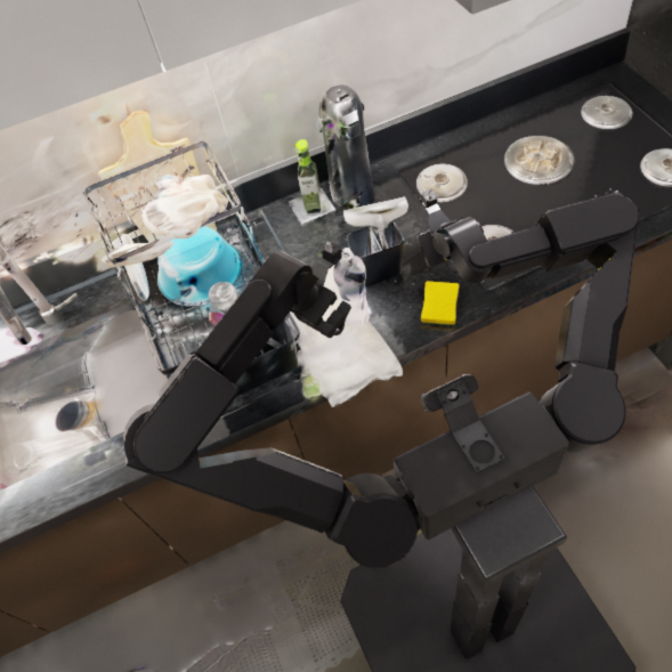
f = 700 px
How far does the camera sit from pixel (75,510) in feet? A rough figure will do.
About 5 ft

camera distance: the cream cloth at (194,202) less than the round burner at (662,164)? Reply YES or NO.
YES

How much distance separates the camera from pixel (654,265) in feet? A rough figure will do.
About 6 ft

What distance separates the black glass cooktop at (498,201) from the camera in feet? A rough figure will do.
About 6 ft

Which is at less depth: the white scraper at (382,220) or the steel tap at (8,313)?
The steel tap

